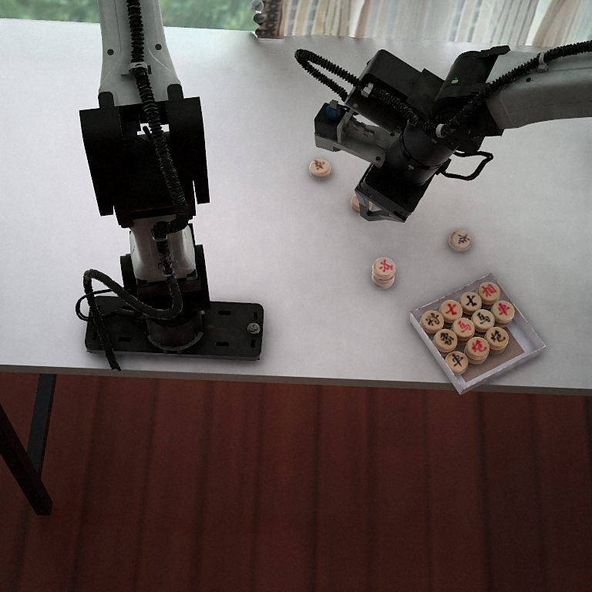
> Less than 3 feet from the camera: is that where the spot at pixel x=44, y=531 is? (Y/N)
N
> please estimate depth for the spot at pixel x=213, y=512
6.1 feet
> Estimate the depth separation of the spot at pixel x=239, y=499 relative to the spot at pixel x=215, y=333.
2.2 feet
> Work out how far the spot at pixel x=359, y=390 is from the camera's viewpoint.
6.5 feet
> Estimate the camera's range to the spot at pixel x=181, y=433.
6.4 feet
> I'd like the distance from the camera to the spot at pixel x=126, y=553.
6.0 feet
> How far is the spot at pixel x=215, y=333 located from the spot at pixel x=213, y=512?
2.4 feet
